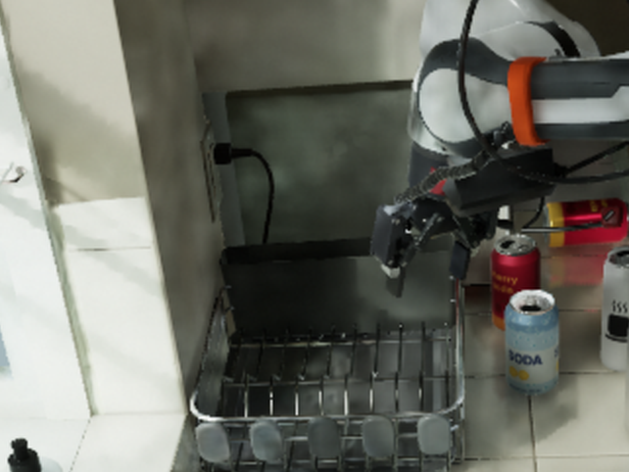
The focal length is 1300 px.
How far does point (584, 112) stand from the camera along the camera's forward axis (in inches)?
39.98

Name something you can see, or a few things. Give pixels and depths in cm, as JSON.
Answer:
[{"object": "grey metal dish rack", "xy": [216, 447], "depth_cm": 140.1}]

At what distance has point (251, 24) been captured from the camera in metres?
1.60

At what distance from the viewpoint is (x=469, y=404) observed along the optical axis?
1608mm

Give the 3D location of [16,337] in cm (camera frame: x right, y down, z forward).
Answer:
(-33.5, 11.5, 146.0)

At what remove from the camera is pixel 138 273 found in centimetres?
141.1

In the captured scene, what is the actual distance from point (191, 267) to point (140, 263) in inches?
5.95

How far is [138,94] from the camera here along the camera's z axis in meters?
1.34

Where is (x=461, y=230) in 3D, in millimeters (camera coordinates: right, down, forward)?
(150, -5, 1331)

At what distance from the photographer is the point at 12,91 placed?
51.82 inches

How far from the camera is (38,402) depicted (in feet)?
4.92

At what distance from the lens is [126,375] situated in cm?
147.5
